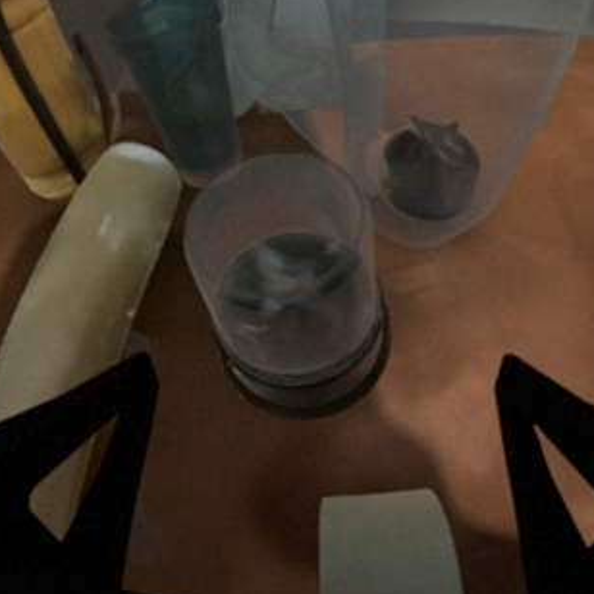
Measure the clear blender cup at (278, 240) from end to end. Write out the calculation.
Real size ≈ 10.2 cm
Edges: (269, 150), (294, 385)
Size in the image = sqrt((294 - 269)^2 + (385 - 150)^2) = 236 px
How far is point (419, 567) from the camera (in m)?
0.11
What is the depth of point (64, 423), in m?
0.07
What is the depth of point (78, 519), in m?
0.09
